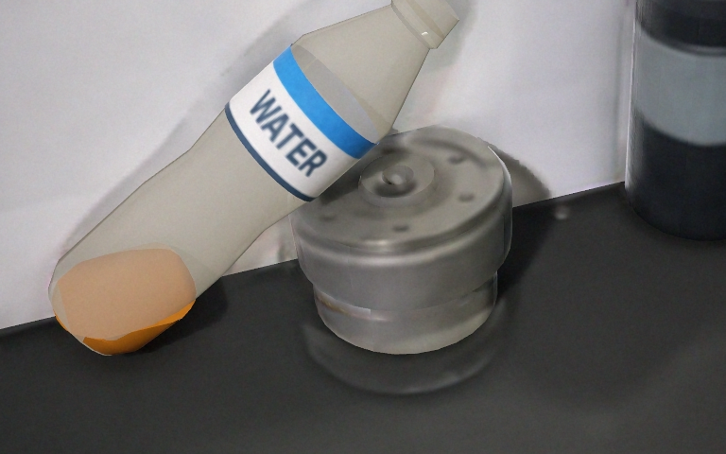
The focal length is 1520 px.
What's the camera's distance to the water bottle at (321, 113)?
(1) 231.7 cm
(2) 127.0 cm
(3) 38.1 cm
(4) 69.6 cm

4

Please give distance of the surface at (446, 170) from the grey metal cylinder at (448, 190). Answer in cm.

1.6 cm

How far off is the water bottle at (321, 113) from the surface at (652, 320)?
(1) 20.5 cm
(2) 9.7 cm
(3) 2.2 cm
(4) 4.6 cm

1

